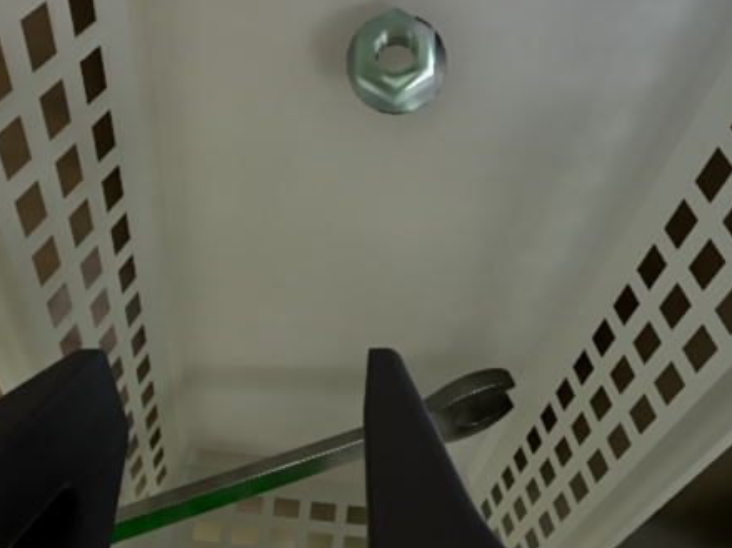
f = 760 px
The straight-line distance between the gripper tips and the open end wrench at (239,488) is 4.2 inches.
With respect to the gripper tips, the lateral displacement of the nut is 0.5 inches to the right.
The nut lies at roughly 4.8 inches from the camera.
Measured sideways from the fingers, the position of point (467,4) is 1.2 inches to the right.
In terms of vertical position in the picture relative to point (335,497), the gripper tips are further up.
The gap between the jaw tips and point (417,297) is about 4.0 inches.
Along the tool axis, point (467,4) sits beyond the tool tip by 2.6 inches.
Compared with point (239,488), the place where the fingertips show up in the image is higher.
